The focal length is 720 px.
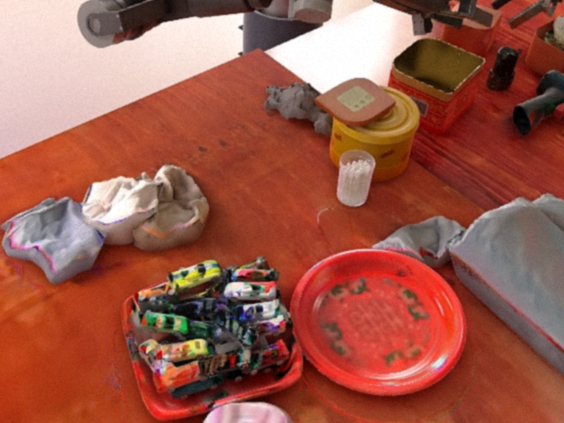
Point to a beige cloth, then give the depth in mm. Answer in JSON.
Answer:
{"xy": [182, 205], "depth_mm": 1118}

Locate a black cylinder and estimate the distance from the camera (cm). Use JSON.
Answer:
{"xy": [506, 65], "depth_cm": 136.3}

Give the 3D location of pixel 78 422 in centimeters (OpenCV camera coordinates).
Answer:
(-24.7, 25.6, 87.5)

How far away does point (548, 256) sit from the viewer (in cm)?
104.4

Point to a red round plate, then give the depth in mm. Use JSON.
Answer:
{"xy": [355, 293], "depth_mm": 1033}

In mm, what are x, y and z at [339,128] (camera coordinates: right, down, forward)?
(93, -134, 1170)

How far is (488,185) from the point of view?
121.3cm

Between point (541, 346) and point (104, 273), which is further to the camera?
point (104, 273)

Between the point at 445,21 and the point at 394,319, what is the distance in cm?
56.1

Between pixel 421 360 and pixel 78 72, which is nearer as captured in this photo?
pixel 421 360

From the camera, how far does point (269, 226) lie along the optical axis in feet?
3.68

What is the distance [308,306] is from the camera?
39.60 inches

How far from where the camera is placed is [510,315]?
1002 mm

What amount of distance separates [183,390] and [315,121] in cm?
57.2

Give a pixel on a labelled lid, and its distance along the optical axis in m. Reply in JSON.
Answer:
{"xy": [358, 109], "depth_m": 1.152}

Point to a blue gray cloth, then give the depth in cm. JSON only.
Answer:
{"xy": [72, 242], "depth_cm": 104.8}

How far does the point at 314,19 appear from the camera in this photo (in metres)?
1.08

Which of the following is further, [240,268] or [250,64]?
[250,64]

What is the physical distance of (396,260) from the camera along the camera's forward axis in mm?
1055

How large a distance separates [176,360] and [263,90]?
0.63m

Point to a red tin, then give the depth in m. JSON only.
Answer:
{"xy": [428, 60], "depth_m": 1.387}

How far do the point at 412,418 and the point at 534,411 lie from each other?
0.16 meters

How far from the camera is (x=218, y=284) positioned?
988 millimetres
